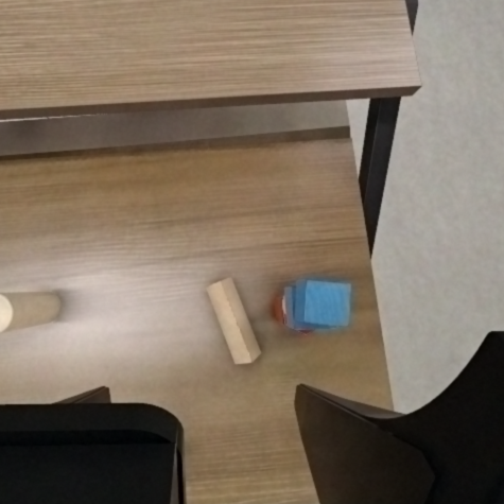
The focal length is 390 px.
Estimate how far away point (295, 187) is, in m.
0.398
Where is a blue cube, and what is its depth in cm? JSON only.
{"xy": [326, 294], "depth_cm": 25.0}
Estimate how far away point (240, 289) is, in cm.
37.5
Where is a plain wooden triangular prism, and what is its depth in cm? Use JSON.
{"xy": [221, 301], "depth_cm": 35.8}
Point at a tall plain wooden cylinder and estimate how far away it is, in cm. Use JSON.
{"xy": [7, 308], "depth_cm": 27.5}
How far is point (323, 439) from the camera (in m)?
0.120
